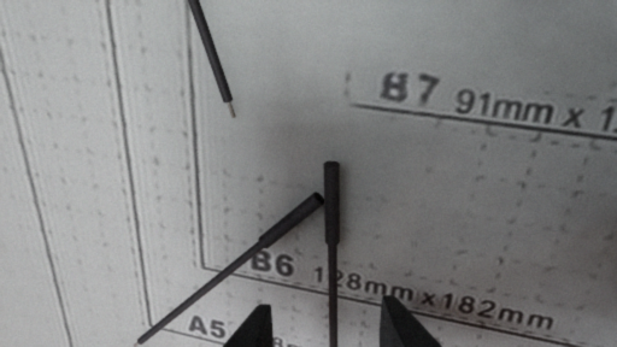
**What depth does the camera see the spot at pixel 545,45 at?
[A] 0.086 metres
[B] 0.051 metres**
A

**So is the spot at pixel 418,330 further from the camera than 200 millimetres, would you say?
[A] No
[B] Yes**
A

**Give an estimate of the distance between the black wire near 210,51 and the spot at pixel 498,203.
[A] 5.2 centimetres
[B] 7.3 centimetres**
B

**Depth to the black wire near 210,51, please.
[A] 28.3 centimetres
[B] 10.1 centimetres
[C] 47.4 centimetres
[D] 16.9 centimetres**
B

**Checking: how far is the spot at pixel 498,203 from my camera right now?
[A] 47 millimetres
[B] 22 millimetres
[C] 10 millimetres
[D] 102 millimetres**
D

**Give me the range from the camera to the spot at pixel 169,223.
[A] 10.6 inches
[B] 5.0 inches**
B

